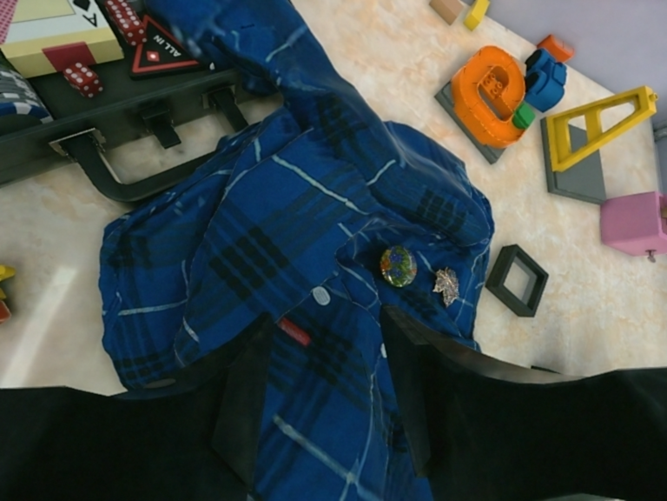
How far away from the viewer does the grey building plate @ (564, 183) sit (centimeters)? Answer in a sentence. In this image, the depth of the grey building plate @ (564, 183) is roughly 45.0 centimeters.
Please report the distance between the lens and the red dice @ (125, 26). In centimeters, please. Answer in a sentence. The range from the camera to the red dice @ (125, 26) is 21.8 centimeters.
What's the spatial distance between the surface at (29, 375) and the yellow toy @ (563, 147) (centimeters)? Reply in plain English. Straight-line distance, the surface at (29, 375) to the yellow toy @ (563, 147): 66.7 centimeters.
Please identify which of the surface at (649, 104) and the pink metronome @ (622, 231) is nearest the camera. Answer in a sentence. Looking at the surface at (649, 104) and the pink metronome @ (622, 231), what sits nearer the lens is the surface at (649, 104).
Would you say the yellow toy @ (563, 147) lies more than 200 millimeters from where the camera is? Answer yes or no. yes
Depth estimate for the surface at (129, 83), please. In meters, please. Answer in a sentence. The surface at (129, 83) has a depth from the camera of 0.233 meters.
